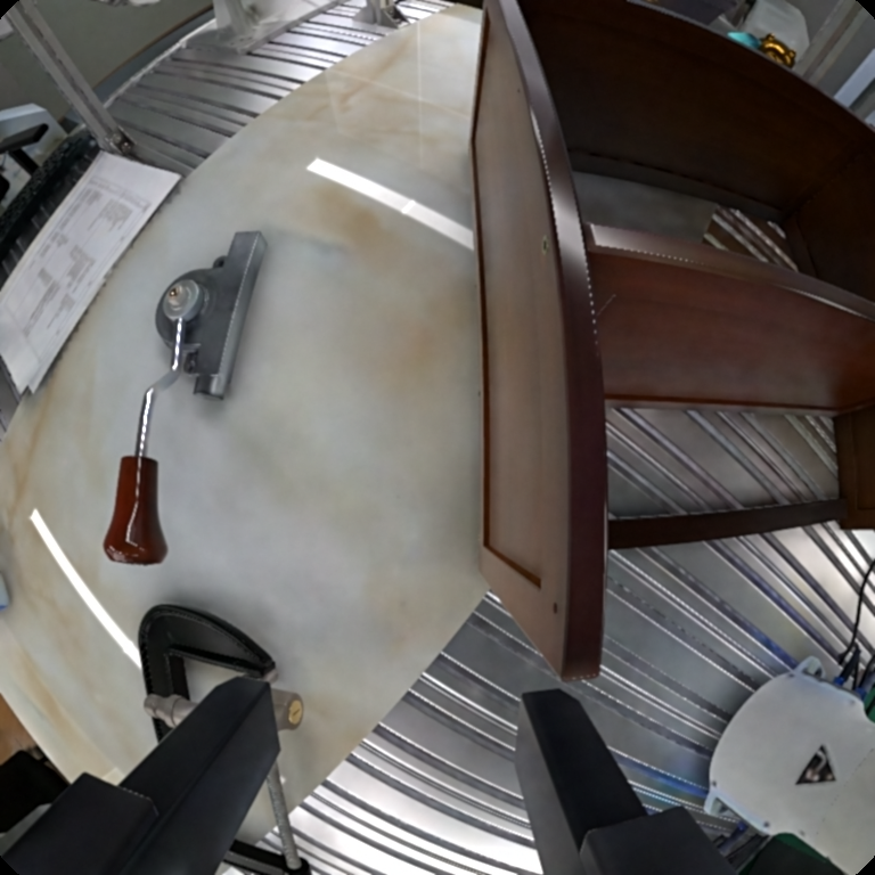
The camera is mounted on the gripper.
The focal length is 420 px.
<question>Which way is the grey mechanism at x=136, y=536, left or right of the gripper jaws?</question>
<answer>left</answer>
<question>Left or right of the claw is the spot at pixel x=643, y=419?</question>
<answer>right</answer>
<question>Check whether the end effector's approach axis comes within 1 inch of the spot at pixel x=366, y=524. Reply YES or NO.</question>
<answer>NO.</answer>
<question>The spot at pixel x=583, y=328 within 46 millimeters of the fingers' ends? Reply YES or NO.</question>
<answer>NO.</answer>
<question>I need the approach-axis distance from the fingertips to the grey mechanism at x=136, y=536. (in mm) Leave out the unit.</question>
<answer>145</answer>
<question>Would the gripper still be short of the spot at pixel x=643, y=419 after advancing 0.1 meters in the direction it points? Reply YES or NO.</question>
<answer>YES.</answer>
